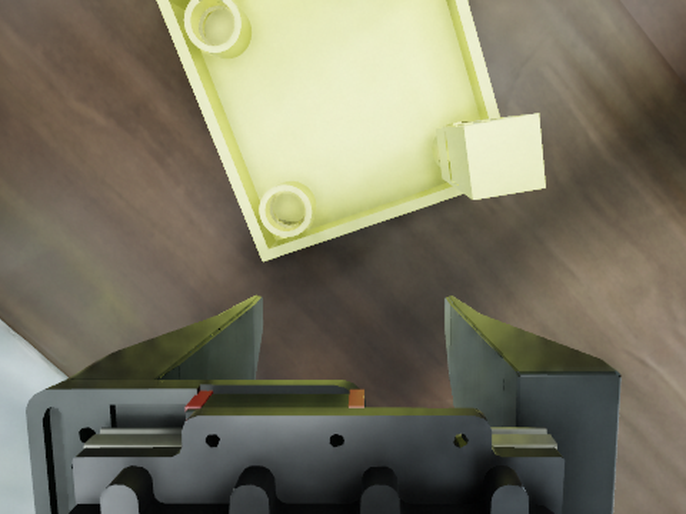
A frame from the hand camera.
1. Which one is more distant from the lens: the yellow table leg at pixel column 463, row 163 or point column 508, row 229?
point column 508, row 229
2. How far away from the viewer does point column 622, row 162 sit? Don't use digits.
three hundred twenty-six millimetres
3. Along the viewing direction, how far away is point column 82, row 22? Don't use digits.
three hundred twenty-eight millimetres
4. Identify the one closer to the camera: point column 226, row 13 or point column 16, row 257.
point column 226, row 13
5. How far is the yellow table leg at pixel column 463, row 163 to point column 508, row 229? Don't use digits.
one hundred thirty-seven millimetres
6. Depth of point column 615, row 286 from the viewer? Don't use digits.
three hundred forty-five millimetres
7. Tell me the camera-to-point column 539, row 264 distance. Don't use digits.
three hundred forty-five millimetres
